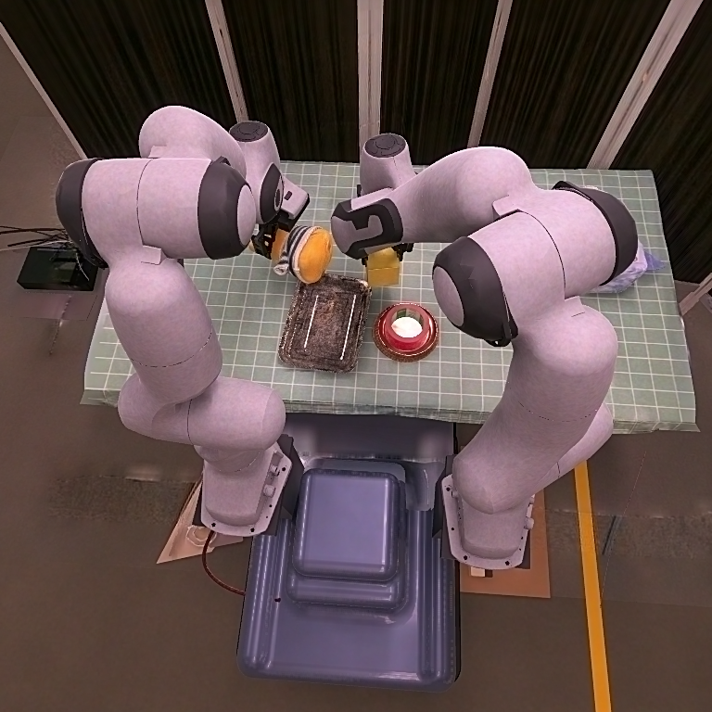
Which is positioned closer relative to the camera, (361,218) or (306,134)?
(361,218)

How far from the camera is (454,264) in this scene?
1.708 ft

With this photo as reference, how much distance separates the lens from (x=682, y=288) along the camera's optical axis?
1.908m

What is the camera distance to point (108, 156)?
1724 mm

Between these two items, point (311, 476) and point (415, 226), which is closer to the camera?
point (415, 226)

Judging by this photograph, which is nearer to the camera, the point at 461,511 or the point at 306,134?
the point at 461,511

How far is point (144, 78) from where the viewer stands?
1.561 meters

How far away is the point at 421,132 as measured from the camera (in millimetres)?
1736

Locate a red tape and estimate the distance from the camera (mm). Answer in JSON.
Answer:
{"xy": [418, 312], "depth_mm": 1219}

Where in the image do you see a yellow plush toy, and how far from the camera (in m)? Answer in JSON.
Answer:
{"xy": [300, 251], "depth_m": 1.171}

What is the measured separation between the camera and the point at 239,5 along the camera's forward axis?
56.19 inches

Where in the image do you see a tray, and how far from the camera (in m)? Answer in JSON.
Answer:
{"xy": [310, 345], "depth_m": 1.243}

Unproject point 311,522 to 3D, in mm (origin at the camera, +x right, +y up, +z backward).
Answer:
(-89, -330, -1049)

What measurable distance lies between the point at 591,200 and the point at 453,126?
1.450 m

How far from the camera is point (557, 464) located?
732mm

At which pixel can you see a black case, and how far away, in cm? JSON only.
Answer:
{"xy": [61, 275], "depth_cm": 214.3}

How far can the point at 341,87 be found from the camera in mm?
1478

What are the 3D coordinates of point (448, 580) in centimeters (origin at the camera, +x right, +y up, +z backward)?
(23.4, -57.1, -134.3)

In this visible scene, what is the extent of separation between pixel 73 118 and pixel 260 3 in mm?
659

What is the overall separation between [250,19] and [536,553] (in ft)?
5.921

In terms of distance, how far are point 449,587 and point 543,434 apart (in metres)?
0.869
